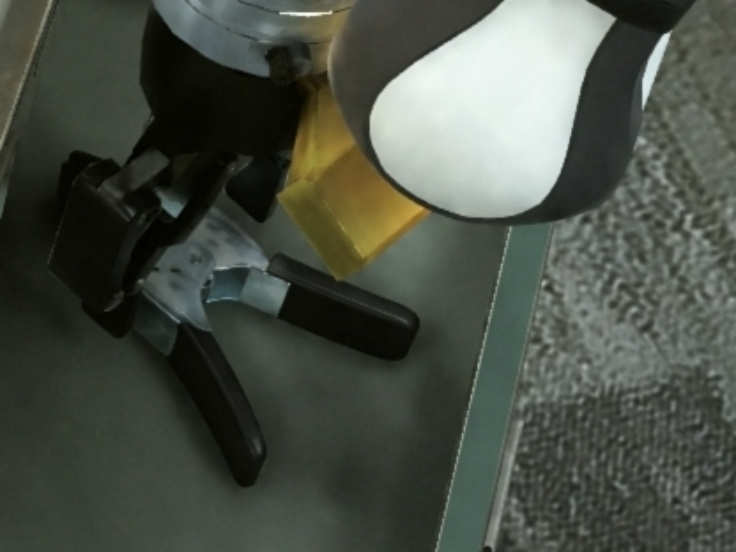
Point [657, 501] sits 2.19 meters from the camera.
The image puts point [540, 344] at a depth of 2.24 meters.
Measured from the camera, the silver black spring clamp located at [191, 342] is 1.33 meters away.
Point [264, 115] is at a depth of 1.23 meters.
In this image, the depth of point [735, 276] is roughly 2.31 meters.
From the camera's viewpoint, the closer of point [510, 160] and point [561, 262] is point [510, 160].
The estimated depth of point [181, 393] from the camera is 1.35 meters.
